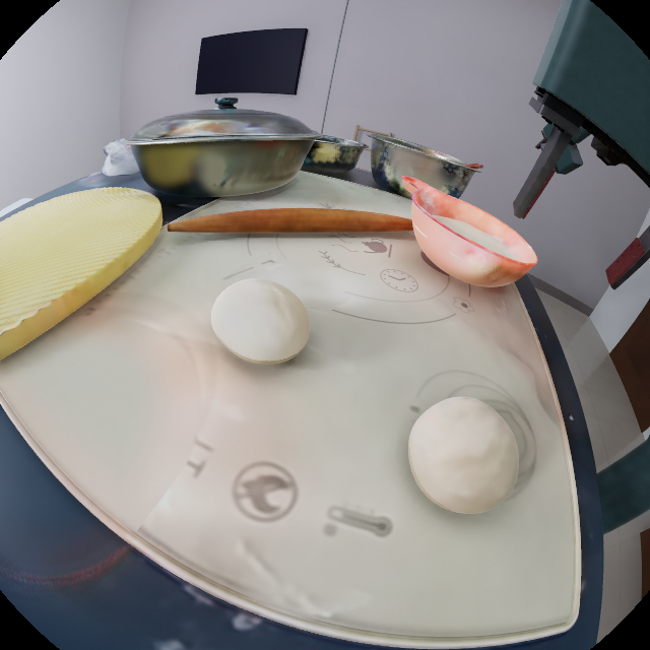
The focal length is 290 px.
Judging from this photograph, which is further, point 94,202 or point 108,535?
point 94,202

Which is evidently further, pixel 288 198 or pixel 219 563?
pixel 288 198

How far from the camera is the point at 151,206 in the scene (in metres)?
0.291

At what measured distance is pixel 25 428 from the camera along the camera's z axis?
0.317 feet

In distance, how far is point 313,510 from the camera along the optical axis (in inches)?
4.44

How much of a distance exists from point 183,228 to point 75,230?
0.144 m

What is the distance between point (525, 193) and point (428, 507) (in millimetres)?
188

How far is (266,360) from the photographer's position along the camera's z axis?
0.516 ft

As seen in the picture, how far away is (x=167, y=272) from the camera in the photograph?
8.90 inches

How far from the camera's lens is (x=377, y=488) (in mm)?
125

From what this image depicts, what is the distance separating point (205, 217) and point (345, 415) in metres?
0.237

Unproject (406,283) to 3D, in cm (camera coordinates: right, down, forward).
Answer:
(8.0, -4.0, 27.5)

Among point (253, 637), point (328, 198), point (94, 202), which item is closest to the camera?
point (253, 637)

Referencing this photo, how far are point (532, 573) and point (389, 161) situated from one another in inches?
24.81

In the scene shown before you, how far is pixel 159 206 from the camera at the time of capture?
29.1cm

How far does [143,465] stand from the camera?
0.361 ft

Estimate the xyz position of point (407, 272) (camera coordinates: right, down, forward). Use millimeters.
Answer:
(87, -55, 293)

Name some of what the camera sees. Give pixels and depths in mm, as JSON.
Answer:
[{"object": "steel pot lid", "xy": [243, 121], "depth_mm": 304}, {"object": "brown wooden rolling pin", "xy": [283, 220], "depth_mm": 292}, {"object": "pink flour bowl", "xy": [493, 259], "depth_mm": 242}, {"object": "large lidded pot", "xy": [243, 159], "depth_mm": 325}, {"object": "yellow round ribbed mat", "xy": [69, 236], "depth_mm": 220}]
